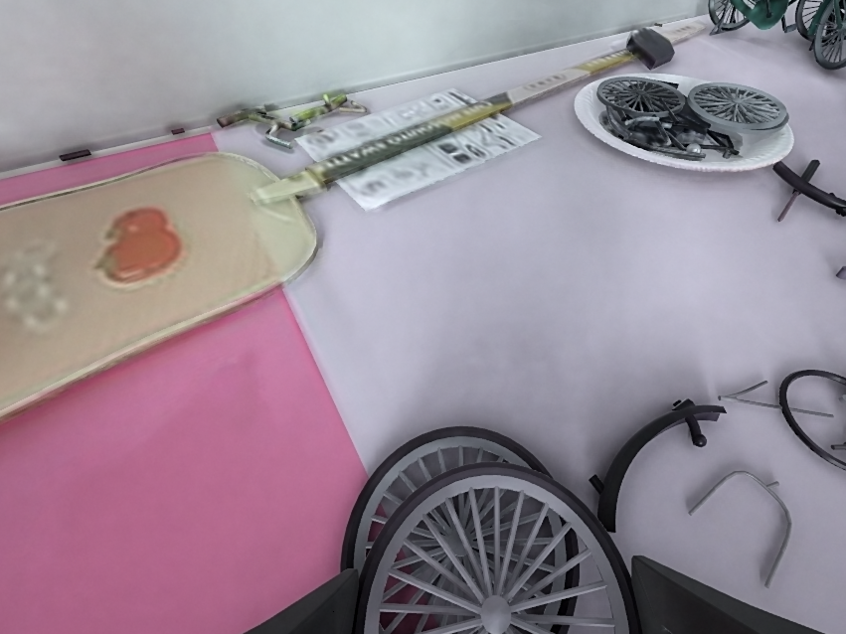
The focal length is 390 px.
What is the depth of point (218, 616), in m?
0.105
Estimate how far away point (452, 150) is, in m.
0.260
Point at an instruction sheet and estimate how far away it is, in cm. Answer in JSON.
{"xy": [410, 164], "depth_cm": 24.8}
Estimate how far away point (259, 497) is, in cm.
12.5
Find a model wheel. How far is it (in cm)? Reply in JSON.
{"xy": [491, 612], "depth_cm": 9.0}
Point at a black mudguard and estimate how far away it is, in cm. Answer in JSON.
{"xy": [829, 199], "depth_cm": 21.9}
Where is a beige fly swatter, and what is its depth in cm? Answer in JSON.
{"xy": [222, 222], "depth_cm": 20.9}
